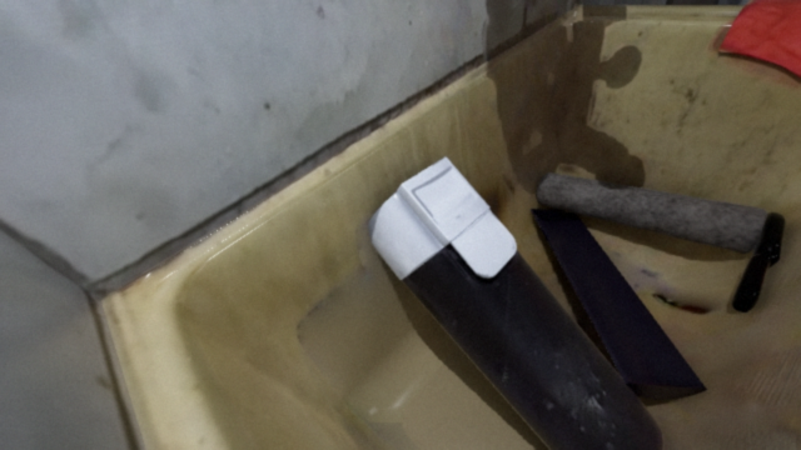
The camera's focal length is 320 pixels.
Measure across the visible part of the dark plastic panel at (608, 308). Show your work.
Real size ≈ 30.0 cm
Edge pixels: (534, 208), (675, 398)
Size in the image = sqrt((675 - 534)^2 + (398 - 208)^2) = 237 px
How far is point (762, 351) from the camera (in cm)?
26.2
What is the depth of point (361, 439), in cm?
33.5
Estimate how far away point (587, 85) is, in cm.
45.2
